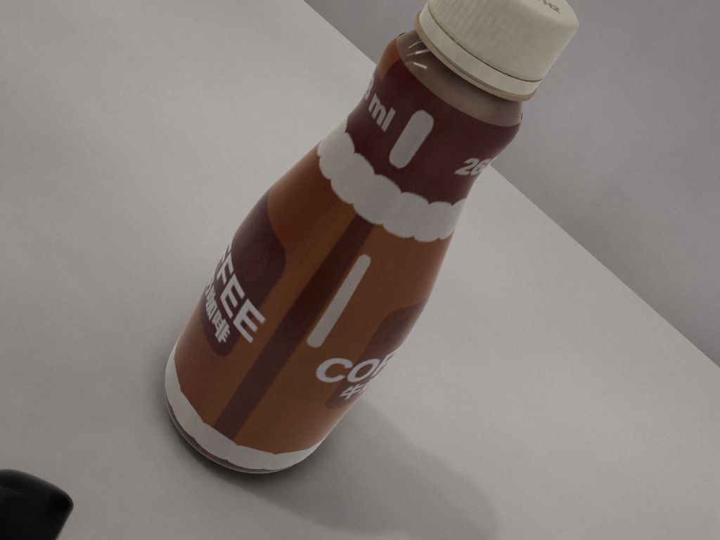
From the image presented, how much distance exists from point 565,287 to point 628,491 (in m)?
0.131

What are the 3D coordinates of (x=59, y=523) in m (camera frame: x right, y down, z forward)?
(-0.052, 0.043, 0.131)

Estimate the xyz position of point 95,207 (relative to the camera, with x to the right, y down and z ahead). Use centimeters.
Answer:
(-10.3, -2.4, 29.6)

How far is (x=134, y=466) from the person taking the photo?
22.9 centimetres

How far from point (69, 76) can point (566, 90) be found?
30.1cm

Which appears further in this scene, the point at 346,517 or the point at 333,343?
the point at 346,517

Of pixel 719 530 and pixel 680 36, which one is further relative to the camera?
pixel 680 36

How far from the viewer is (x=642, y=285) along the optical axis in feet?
1.576

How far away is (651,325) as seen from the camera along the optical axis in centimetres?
45.1

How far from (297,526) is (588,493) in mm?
140

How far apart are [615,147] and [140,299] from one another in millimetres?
322

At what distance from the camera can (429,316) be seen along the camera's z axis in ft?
1.155

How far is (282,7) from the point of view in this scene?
50.7cm

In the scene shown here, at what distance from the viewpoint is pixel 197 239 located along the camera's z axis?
12.26 inches

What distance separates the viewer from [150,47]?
1.294 ft

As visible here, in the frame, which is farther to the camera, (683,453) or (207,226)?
(683,453)

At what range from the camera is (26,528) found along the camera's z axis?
126mm
